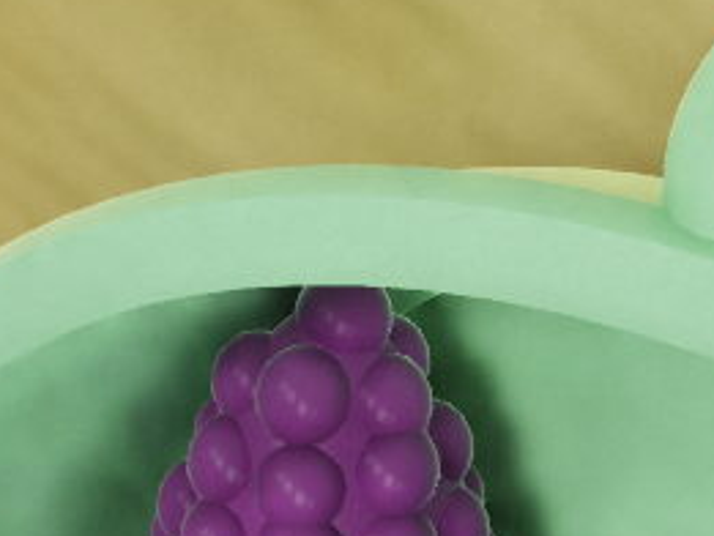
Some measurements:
Between the surface at <132, 285> and the surface at <630, 80>, the object deeper in the scene is the surface at <630, 80>.
Between the surface at <214, 272> and the surface at <34, 493>, the object deeper in the scene is the surface at <34, 493>.
Between the surface at <638, 417> and the surface at <575, 247>, the object deeper in the scene is the surface at <638, 417>.
The surface at <389, 203> has a depth from the camera of 3.7 inches.
